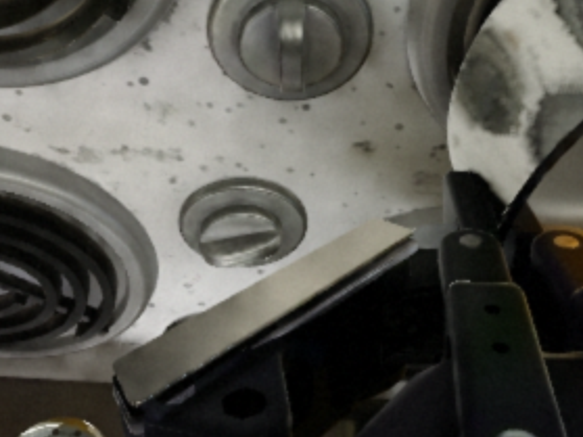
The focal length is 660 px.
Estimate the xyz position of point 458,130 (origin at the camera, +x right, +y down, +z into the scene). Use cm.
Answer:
(4.4, -2.3, 17.0)

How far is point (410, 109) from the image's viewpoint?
0.241 m

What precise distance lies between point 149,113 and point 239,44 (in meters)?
0.050

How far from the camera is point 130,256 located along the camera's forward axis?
28.3cm

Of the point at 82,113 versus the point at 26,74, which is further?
the point at 82,113

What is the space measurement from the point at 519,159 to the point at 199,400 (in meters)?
0.083

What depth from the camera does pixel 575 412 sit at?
86 mm

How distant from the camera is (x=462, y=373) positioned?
0.085 m

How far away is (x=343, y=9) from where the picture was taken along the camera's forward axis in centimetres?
20.4

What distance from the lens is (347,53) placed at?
0.216 m

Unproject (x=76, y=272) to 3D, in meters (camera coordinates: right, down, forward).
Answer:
(-0.088, 0.022, 0.282)

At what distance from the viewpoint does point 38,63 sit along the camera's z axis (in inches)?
8.29

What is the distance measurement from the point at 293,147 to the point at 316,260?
0.474 ft

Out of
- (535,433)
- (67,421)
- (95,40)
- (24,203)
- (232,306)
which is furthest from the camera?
(67,421)

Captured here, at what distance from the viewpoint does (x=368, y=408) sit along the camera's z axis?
1.319ft

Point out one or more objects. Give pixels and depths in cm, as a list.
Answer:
- round perforated disc (88, 435): 29.1 cm
- hob knob (289, 57): 19.9 cm

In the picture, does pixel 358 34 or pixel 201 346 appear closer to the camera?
pixel 201 346

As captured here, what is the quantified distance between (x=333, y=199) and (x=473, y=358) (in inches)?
7.49
